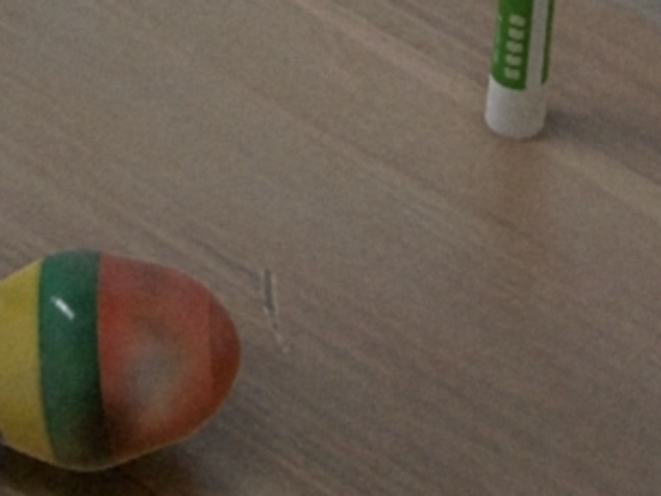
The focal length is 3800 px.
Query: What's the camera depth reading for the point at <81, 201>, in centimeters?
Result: 113.6 centimeters or so.
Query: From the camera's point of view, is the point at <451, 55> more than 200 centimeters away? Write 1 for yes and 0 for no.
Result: 0
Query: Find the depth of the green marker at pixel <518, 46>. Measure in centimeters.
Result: The green marker at pixel <518, 46> sits about 114.6 centimeters away.
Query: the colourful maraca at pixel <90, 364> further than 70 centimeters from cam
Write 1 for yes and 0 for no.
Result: 1
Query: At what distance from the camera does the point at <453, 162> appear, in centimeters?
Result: Depth: 115.8 centimeters.
